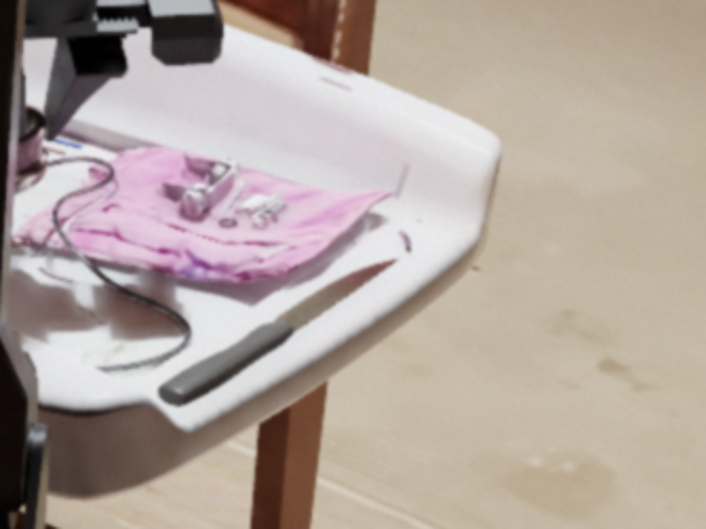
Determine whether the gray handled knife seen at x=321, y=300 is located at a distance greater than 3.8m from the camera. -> no
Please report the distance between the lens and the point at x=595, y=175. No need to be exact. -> 3.2m
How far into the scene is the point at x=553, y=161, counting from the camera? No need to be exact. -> 3.2m
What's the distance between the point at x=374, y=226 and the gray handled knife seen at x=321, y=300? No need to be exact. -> 0.1m
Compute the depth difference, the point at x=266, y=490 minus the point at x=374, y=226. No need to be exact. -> 0.3m
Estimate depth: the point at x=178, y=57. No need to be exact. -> 1.7m
